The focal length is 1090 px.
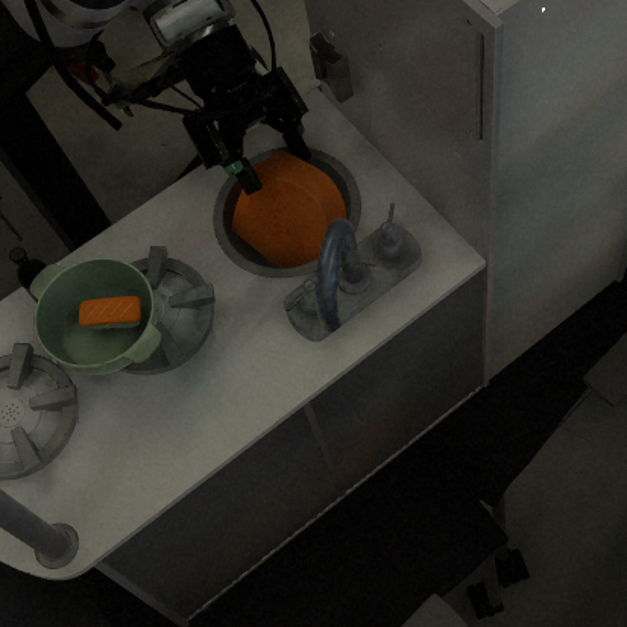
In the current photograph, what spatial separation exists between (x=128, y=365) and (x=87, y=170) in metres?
1.302

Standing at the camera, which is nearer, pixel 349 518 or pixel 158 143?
pixel 349 518

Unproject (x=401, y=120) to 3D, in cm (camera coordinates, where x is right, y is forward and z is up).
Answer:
(8.8, 107.7, 19.4)

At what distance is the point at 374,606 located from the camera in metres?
1.418

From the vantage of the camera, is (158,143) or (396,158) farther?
(158,143)

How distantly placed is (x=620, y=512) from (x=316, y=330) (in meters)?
0.975

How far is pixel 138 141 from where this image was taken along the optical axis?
2.345 meters

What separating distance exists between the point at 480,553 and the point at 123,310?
61.6cm

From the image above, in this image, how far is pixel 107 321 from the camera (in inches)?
42.50

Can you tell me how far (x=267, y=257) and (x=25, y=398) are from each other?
295 mm

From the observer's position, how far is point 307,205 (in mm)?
1131

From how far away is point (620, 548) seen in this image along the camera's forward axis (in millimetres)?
1841

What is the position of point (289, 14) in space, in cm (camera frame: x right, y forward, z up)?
(-5.6, 243.3, 68.2)

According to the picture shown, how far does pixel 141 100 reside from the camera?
40.89 inches

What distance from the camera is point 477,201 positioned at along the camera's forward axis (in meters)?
1.041

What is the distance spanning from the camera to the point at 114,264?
1.100 metres

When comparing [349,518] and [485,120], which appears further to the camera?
[349,518]
